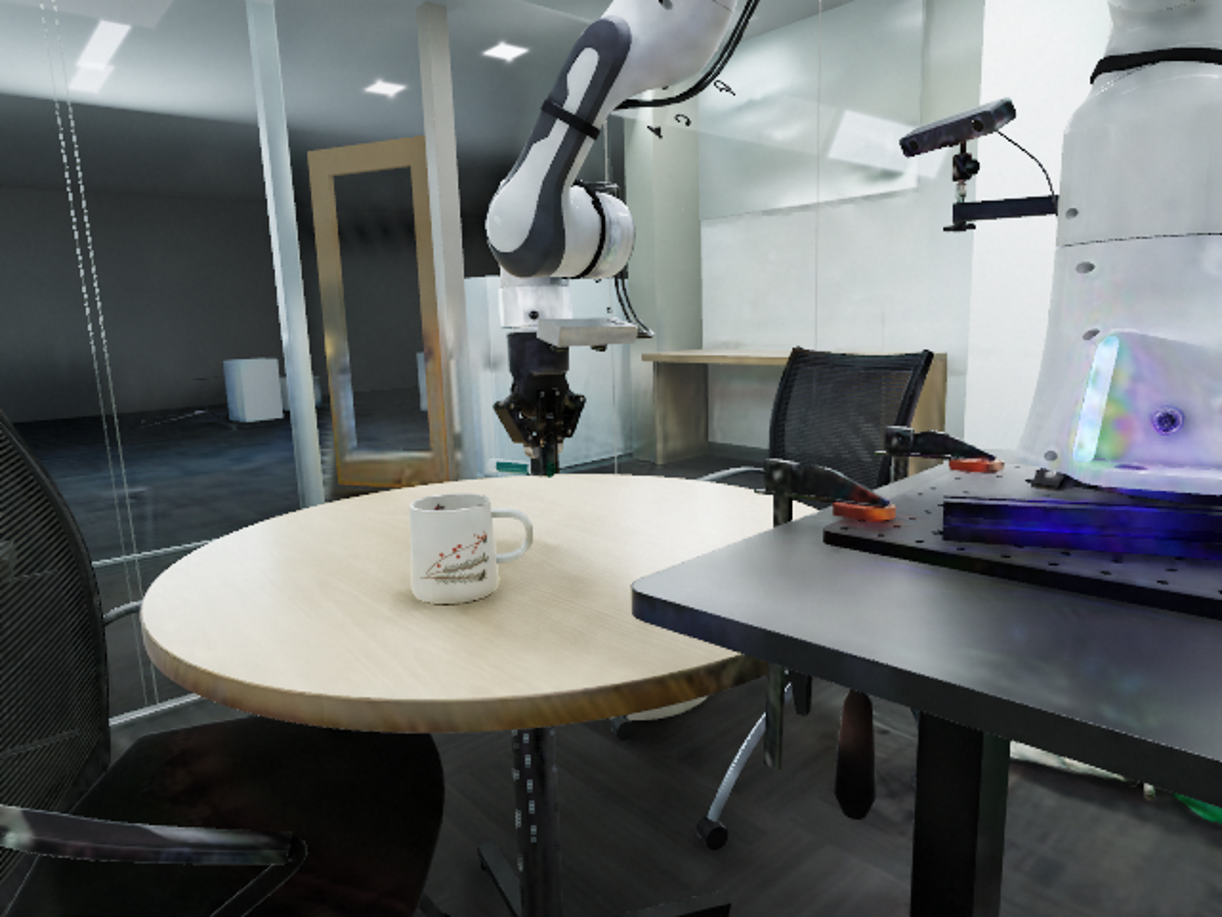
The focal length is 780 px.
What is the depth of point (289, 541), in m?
1.123
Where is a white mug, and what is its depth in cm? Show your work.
Location: (464, 564)
Edges: (410, 550), (530, 547)
Span in pixels = sqrt((530 - 410)^2 + (550 - 547)^2) = 120 px
True span ≈ 13.2 cm
Depth = focal length * true span / span in pixels = 780 * 13.2 / 120 = 85.8 cm
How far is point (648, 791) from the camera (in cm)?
172.1
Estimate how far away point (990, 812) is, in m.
0.608
